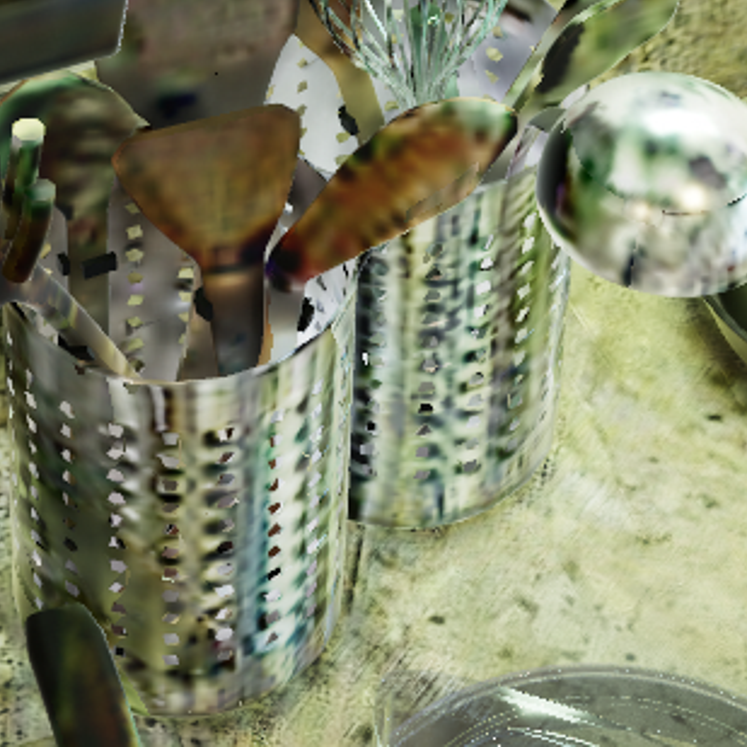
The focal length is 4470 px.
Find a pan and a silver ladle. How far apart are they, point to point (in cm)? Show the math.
Pan: at (64, 675), depth ≈ 142.8 cm
Silver ladle: at (673, 141), depth ≈ 145.1 cm
Difference across the image ≈ 26.1 cm
Depth difference = 145.1 − 142.8 = 2.3 cm
Distance = √(difference across the image² + depth difference²) = √(26.1² + 2.3²) = 26.2 cm
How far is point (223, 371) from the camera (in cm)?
154.0
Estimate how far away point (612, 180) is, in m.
1.45
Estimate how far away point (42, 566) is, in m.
1.55
